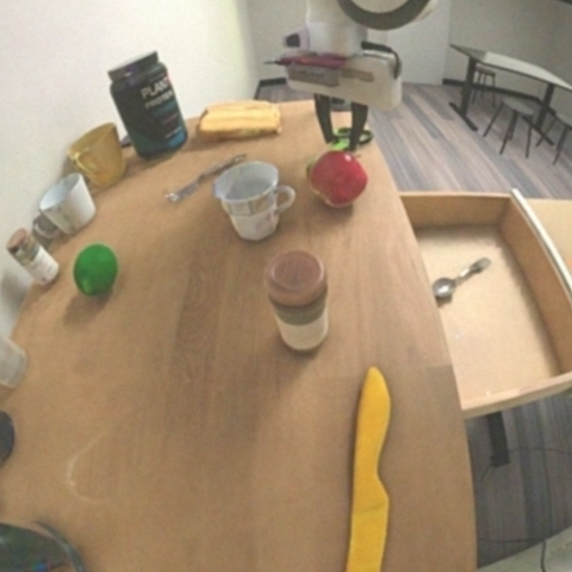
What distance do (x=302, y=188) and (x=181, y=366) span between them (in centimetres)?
31.6

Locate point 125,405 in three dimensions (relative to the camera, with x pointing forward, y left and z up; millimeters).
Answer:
(289, 182, -135)

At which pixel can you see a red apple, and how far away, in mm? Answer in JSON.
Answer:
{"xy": [334, 168], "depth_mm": 359}

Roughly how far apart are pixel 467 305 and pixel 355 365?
1.206 feet

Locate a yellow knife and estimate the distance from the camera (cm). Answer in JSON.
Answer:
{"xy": [368, 532], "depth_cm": 19.0}

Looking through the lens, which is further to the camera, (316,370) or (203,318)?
(203,318)

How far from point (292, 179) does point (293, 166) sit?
0.04 metres

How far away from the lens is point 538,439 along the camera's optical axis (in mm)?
865

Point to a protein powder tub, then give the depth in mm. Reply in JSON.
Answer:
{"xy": [141, 113], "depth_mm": 487}

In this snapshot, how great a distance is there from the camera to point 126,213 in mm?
490

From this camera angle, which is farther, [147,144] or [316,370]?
[147,144]

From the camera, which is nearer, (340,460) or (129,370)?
(340,460)

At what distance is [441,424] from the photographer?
0.786 ft

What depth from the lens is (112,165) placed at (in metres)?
0.54

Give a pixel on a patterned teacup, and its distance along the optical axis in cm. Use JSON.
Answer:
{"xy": [240, 182], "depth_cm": 39.2}

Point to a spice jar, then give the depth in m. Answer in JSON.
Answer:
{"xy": [22, 242], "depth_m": 0.337}

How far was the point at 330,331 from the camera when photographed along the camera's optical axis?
314mm

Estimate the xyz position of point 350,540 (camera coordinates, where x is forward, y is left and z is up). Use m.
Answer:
(0.189, -0.053, -0.219)

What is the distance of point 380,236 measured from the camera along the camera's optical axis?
0.38 meters

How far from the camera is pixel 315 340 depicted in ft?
0.92

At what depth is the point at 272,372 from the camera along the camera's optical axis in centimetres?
29.6

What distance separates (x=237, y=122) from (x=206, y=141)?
83 mm
